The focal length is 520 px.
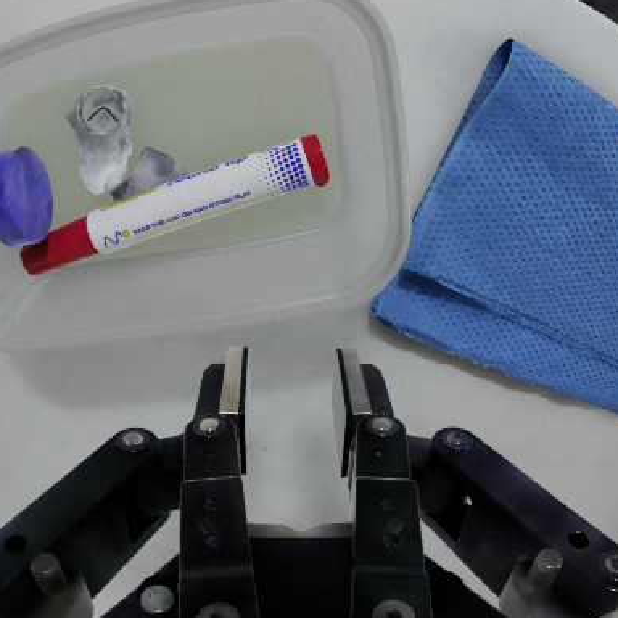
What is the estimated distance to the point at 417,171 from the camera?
0.212m

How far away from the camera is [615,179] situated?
8.10 inches

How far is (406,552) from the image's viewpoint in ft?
0.268

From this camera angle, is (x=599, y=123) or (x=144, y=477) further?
(x=599, y=123)

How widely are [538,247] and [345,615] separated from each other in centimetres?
19.3

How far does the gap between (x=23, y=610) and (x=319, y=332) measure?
182 millimetres

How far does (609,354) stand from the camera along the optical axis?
0.249 m

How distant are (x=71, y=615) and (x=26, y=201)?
0.509 feet

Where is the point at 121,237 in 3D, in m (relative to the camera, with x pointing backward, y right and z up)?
(-0.195, -0.074, 0.028)

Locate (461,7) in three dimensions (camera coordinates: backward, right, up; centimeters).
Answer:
(-18.2, 6.3, 12.1)

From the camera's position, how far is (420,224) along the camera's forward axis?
0.215 meters

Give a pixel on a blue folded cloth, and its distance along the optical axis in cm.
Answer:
(581, 214), 21.6 cm

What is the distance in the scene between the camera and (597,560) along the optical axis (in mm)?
81

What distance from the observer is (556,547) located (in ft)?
0.282

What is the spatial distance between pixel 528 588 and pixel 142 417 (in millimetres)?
217

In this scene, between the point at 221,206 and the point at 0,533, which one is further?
the point at 221,206

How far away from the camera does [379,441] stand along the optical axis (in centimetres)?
11.7

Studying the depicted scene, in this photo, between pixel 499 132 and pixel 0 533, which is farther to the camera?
pixel 499 132
